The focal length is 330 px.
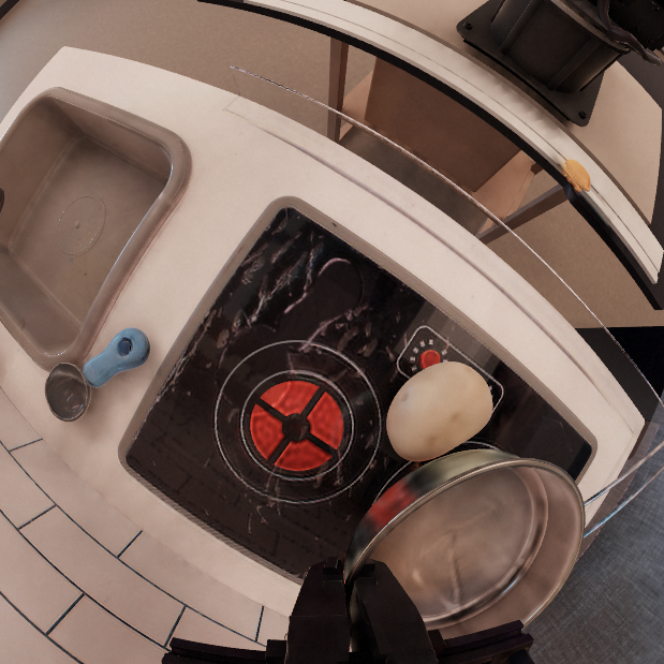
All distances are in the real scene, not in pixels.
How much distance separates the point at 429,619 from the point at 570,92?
0.348 meters

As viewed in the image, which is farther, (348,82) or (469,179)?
(348,82)

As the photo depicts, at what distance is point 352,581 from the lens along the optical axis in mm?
81

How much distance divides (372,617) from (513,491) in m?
0.083

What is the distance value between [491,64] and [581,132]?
0.295 feet

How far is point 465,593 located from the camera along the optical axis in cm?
11.1

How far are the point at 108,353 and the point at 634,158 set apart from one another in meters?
0.438

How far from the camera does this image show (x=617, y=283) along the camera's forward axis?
0.860m

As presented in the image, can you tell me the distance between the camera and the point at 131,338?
0.515 feet

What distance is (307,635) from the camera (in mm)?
57

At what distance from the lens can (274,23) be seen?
83.0 centimetres

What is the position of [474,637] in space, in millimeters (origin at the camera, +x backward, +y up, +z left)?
(-57, -82, -40)

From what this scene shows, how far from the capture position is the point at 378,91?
53.4 centimetres

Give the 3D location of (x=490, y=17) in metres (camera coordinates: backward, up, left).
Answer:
(-0.164, 0.257, -0.132)

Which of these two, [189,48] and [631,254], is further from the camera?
[189,48]

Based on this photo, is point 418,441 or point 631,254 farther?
point 631,254

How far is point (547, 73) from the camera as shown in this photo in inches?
5.97
